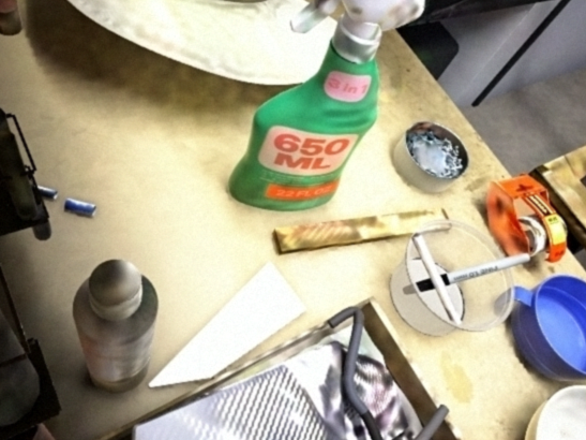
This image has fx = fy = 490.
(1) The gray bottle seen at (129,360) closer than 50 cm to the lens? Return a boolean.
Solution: True
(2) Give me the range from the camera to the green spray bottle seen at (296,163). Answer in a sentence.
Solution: The green spray bottle seen at (296,163) sits about 45.3 cm away.
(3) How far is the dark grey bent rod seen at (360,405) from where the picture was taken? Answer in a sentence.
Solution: That's 37.9 cm.
